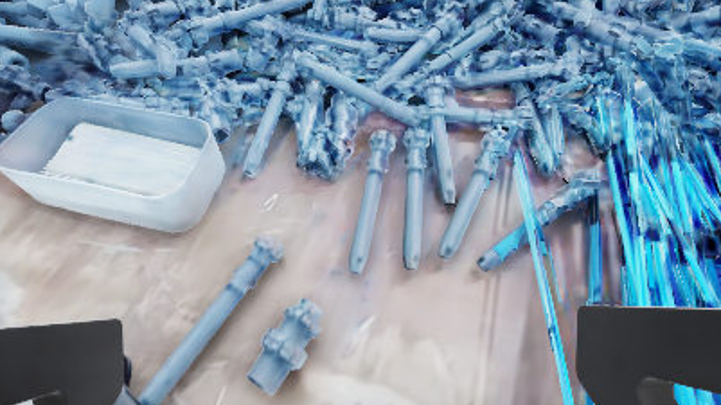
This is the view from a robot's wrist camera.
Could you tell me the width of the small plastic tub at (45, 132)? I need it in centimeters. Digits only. 7.2
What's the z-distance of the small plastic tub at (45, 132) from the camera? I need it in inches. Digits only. 9.4
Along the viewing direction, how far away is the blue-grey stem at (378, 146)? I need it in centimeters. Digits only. 24.4
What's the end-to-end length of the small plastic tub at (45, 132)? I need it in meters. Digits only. 0.129
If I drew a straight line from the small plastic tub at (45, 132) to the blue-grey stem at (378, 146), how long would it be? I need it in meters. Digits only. 0.219
